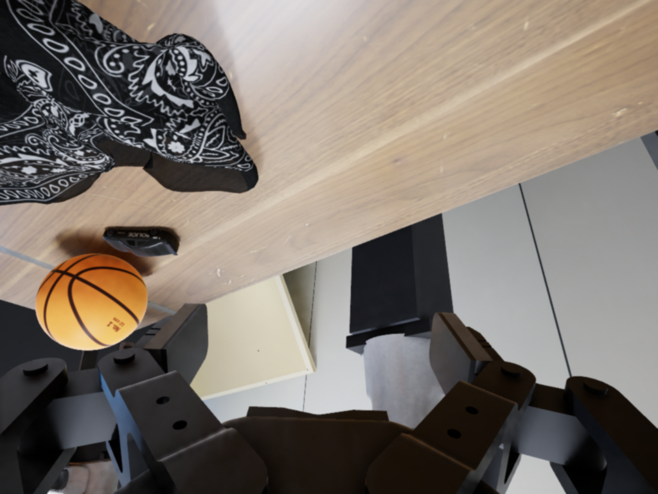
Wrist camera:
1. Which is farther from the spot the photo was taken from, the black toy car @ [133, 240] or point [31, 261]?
point [31, 261]
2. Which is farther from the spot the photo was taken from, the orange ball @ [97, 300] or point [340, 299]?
point [340, 299]
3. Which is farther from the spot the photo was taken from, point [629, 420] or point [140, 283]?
point [140, 283]
